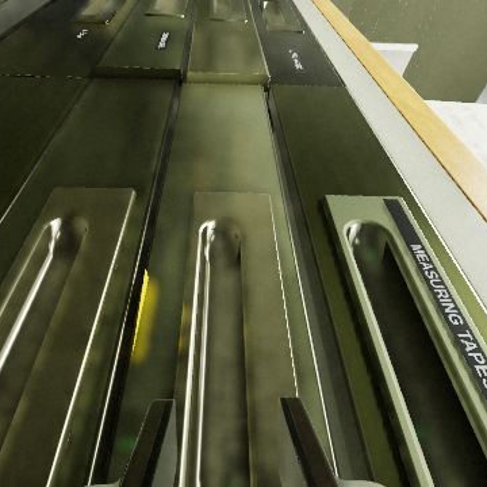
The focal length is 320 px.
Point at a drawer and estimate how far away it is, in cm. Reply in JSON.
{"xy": [221, 22], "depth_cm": 45.4}
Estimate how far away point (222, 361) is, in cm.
15.3
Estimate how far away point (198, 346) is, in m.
0.153
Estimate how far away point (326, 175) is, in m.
0.236
